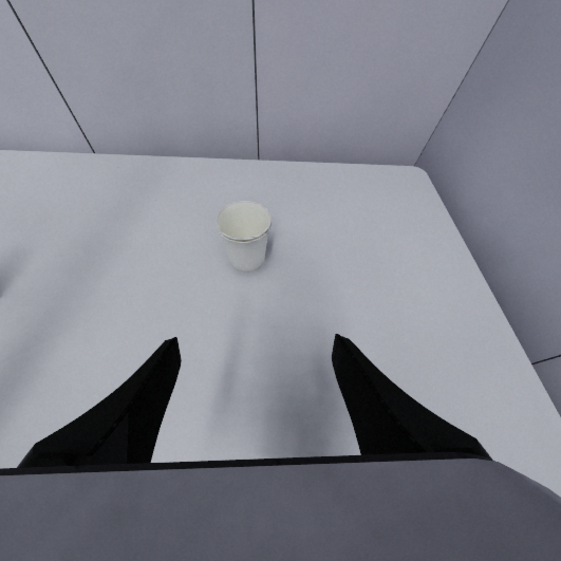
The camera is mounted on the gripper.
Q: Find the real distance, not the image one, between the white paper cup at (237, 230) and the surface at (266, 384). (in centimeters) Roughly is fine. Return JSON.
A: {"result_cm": 21}
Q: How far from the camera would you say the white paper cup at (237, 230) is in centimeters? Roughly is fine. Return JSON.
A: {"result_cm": 36}
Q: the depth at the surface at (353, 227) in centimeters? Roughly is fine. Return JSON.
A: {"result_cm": 43}
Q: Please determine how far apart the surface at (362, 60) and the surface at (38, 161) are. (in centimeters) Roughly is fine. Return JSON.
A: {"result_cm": 73}
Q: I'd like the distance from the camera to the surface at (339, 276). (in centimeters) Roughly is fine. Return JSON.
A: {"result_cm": 37}
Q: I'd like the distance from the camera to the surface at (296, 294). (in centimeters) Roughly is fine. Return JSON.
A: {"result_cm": 35}
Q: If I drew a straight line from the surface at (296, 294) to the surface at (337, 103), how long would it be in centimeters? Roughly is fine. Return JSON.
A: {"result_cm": 42}
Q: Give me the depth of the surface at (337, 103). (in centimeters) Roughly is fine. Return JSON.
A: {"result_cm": 47}
